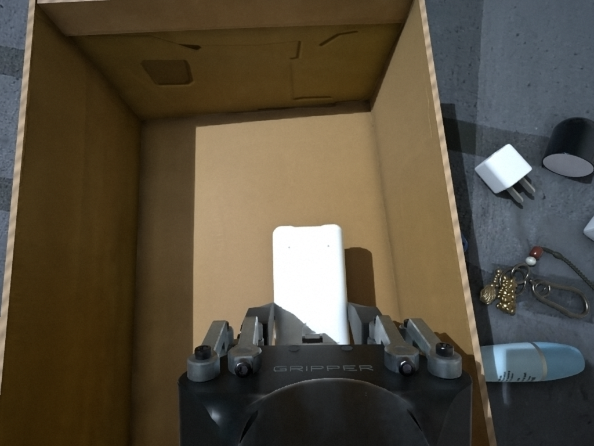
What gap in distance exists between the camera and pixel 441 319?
0.200m

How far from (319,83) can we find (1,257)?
0.957 feet

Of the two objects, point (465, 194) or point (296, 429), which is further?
point (465, 194)

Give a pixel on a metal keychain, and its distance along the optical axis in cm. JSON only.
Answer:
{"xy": [505, 292], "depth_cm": 27.6}

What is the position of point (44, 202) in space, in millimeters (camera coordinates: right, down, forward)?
(-133, -11, 189)

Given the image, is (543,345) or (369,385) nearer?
(369,385)

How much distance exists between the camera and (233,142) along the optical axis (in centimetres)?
30.5

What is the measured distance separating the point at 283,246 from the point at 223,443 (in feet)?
0.448

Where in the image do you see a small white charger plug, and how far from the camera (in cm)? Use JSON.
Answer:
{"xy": [498, 170], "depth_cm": 27.9}

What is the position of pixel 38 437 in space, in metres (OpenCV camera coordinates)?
(-0.125, 0.104, 0.173)

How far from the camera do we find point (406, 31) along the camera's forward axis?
222 mm

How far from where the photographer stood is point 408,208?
9.39 inches

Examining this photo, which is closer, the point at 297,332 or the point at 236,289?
the point at 297,332

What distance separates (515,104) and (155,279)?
0.340 m

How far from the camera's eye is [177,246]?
0.288m

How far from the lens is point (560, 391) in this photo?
0.269 m

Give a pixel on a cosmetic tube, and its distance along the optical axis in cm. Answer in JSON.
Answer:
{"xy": [515, 366], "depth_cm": 24.9}

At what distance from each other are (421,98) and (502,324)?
188 mm

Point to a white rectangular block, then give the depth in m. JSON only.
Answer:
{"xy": [312, 255], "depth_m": 0.224}

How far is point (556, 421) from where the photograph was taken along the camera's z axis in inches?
10.41

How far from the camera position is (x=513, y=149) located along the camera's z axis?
0.923 ft
